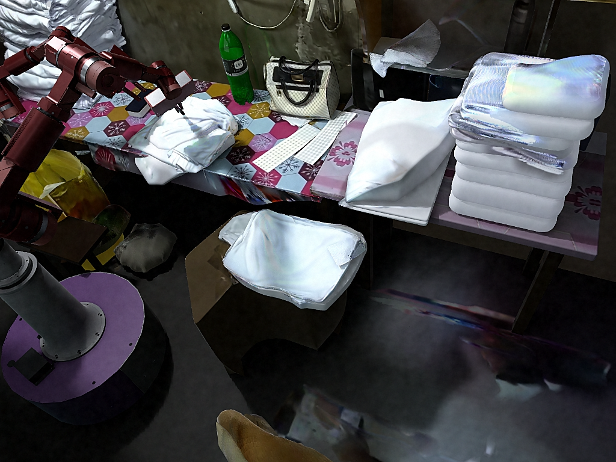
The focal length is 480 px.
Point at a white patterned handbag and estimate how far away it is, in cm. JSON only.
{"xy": [281, 80], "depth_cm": 179.4}
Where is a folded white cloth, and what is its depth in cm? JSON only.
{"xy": [301, 268], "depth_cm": 162.0}
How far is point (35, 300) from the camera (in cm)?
159.1
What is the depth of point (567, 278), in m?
2.146
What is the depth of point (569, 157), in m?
1.190
